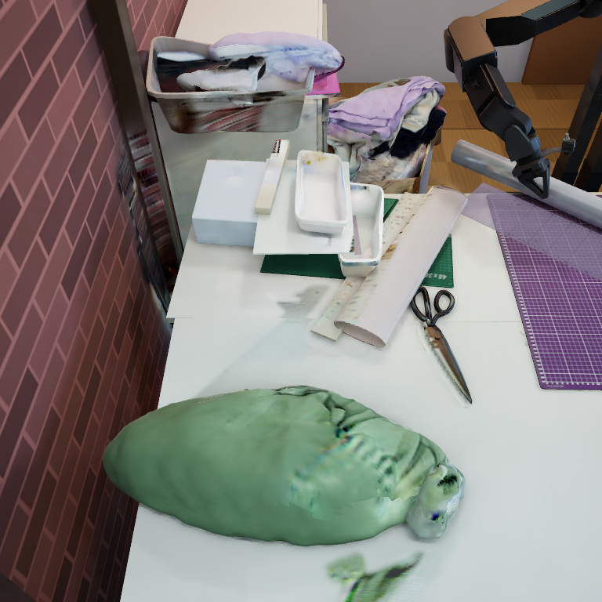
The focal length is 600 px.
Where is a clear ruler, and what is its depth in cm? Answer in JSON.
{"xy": [540, 221], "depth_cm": 149.2}
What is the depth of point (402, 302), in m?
1.277
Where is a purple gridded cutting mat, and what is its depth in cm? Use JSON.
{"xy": [553, 328], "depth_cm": 126.9}
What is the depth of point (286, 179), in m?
1.486
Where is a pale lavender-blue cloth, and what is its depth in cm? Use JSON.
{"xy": [286, 57], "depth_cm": 171.0}
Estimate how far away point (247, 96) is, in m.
1.612
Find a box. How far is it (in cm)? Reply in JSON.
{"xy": [228, 212], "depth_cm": 140.9}
